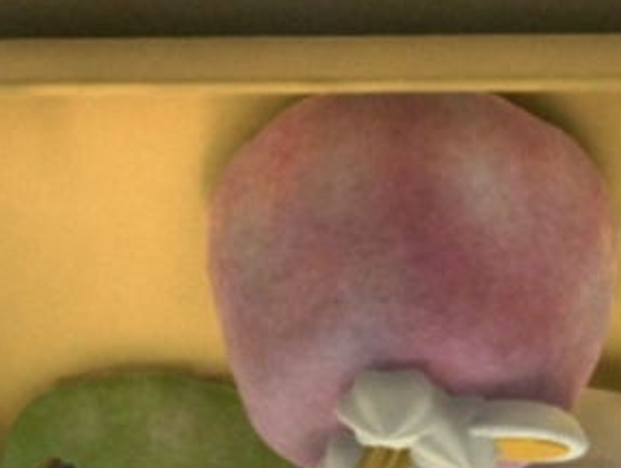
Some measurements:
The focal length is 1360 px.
Report the depth value at the spot at pixel <539, 154>.
Answer: That's 16.2 cm.
From this vantage point, how far off is the spot at pixel <35, 72>?
Answer: It's 15.3 cm away.
Give me the depth of the spot at pixel <9, 211>.
Answer: Roughly 18.6 cm.
Can you tell me whether the spot at pixel <379, 341> or the spot at pixel <232, 449> is closer to the camera?
Answer: That would be the spot at pixel <379, 341>.
Depth estimate for the spot at pixel <444, 310>, please.
Answer: Estimated at 15.0 cm.
